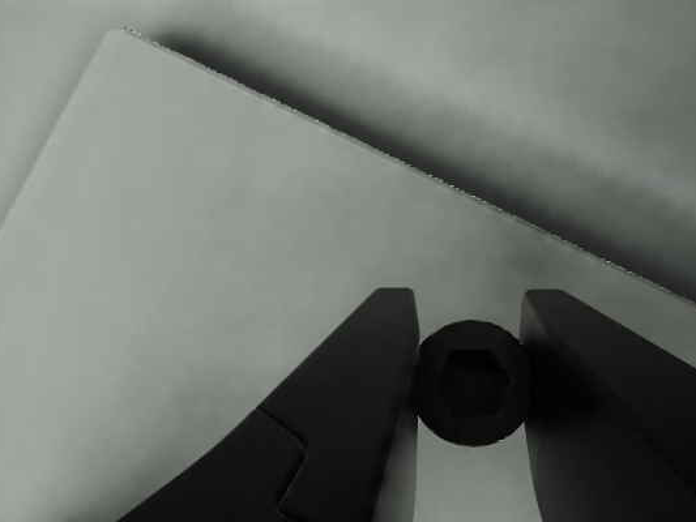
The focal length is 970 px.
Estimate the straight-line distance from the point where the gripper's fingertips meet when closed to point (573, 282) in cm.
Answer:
4.3

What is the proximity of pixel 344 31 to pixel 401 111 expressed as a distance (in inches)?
0.65

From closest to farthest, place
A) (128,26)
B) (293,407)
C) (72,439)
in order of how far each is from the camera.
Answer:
(293,407) < (72,439) < (128,26)

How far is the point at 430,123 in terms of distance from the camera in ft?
0.525

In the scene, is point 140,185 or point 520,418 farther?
point 140,185

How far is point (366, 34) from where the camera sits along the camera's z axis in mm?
162

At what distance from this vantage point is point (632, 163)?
15.8 cm

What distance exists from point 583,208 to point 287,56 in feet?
0.180

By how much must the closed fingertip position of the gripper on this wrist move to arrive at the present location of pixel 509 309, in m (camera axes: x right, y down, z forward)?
(0.012, -0.001, 0.036)

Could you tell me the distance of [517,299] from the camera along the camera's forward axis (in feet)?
0.468

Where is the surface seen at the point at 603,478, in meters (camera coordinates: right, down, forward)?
(0.020, 0.017, 0.076)

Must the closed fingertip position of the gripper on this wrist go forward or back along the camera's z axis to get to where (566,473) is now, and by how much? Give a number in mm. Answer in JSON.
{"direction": "back", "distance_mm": 21}

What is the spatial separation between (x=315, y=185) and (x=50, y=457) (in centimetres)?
5.5

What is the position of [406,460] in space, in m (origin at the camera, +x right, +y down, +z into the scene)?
(0.005, 0.017, 0.081)

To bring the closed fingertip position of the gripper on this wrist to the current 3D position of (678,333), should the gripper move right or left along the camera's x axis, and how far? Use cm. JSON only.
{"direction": "right", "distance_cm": 3.7}

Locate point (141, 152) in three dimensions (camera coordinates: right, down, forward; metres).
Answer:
(-0.031, -0.016, 0.147)

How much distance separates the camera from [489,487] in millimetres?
140

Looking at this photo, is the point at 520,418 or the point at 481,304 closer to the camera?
the point at 520,418

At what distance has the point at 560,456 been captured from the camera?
0.284 ft

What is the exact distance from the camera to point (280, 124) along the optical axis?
0.147m

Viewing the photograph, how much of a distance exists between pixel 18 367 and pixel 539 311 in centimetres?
8.4

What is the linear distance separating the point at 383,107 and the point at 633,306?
5.2 centimetres

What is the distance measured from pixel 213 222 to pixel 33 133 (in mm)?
39

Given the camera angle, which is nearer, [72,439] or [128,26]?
[72,439]

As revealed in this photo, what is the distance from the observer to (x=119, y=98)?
148mm

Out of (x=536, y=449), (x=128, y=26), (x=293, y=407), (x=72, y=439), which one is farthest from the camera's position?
(x=128, y=26)

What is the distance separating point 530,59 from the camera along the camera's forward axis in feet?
0.527
